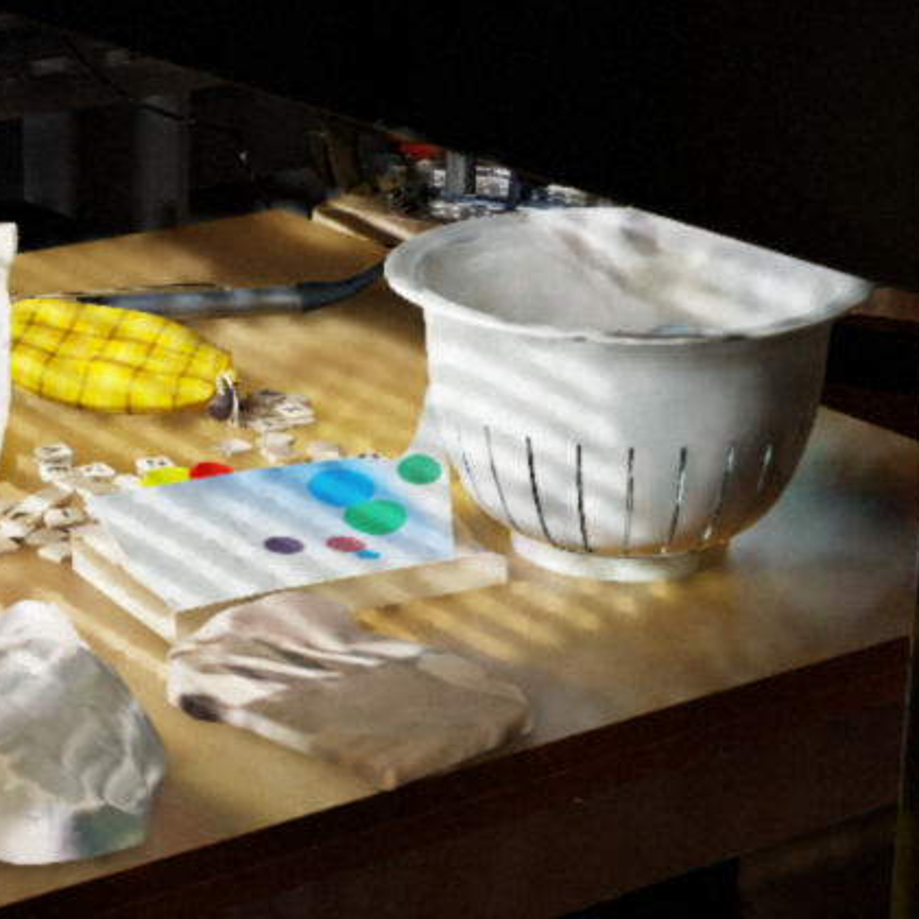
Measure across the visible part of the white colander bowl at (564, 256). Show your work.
Actual size ~ 21.2 cm
Edge pixels: (425, 337), (803, 454)
Apparent size = sqrt((803 - 425)**2 + (454 - 337)**2) = 396 px
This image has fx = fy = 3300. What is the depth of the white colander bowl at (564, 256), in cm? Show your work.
Distance = focal length * actual size / apparent size = 3300 * 21.2 / 396 = 176.7 cm
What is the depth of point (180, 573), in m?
1.72
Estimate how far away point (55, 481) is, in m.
1.92
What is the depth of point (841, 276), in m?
1.80
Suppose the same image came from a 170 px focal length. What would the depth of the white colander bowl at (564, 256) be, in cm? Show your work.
Distance = focal length * actual size / apparent size = 170 * 21.2 / 396 = 9.1 cm
